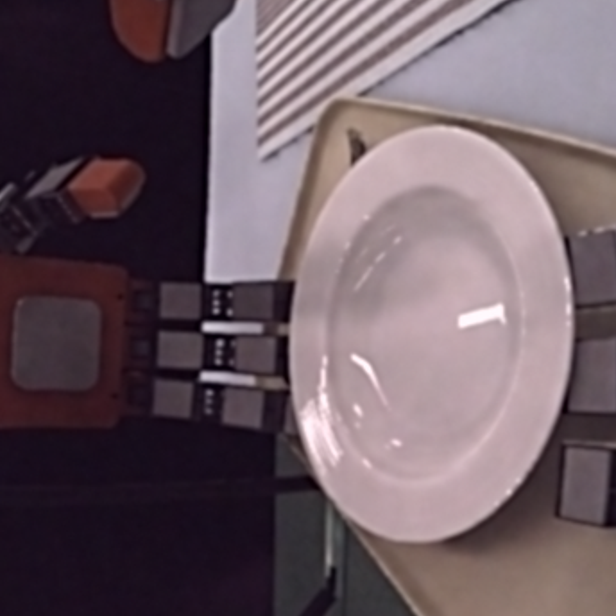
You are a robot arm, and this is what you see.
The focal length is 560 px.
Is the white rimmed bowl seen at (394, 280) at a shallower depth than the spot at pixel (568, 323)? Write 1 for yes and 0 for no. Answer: 0
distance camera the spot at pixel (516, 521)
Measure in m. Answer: Somewhere near 0.256 m.
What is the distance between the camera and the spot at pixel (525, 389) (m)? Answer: It's roughly 0.217 m from the lens.
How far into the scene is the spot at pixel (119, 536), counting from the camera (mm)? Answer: Approximately 1472 mm.
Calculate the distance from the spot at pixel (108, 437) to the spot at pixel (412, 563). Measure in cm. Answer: Roughly 135.2 cm in a straight line.
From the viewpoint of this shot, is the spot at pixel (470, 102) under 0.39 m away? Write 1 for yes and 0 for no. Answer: 1
